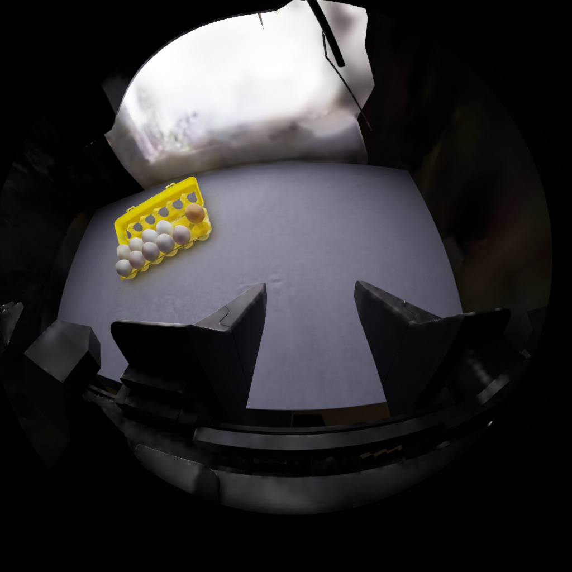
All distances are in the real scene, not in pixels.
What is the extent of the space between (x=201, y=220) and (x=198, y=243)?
0.052 m

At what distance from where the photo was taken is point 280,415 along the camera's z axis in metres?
0.733

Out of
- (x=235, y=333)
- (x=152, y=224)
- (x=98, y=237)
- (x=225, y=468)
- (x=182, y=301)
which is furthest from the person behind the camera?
(x=98, y=237)

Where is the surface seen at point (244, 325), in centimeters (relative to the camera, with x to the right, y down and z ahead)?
(-1.5, 1.5, 7.5)

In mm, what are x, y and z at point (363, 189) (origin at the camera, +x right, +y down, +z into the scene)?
(201, -248, 466)

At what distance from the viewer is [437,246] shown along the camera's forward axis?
0.393 meters

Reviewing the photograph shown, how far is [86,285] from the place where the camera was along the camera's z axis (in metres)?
0.430

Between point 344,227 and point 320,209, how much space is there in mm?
69

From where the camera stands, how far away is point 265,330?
0.354 m

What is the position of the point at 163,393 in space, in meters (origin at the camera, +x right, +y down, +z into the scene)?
(-0.031, 0.028, 0.041)

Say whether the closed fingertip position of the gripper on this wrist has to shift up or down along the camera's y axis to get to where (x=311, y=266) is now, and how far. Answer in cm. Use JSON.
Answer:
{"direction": "up", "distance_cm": 4.1}

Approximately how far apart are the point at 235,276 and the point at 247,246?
0.071m

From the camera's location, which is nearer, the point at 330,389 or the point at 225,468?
the point at 225,468

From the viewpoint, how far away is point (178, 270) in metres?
0.413

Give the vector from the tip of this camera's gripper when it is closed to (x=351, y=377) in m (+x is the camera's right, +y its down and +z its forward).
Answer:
(0.095, 0.152, 0.199)

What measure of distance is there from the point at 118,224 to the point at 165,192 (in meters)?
0.171

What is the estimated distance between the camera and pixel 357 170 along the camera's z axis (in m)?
0.497

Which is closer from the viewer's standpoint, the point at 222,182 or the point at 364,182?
the point at 364,182

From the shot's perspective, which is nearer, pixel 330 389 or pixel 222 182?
pixel 330 389

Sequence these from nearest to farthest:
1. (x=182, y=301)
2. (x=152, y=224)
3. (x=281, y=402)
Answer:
(x=281, y=402), (x=182, y=301), (x=152, y=224)

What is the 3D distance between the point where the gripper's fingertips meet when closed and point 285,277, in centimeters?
27.6

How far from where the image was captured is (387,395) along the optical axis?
73mm

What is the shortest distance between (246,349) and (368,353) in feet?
1.013

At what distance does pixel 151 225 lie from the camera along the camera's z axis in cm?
45.3

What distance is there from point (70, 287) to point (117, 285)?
0.992ft

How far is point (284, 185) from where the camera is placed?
0.485 m

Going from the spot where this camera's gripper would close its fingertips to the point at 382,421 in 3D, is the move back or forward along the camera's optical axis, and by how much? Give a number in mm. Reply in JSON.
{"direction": "back", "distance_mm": 73}
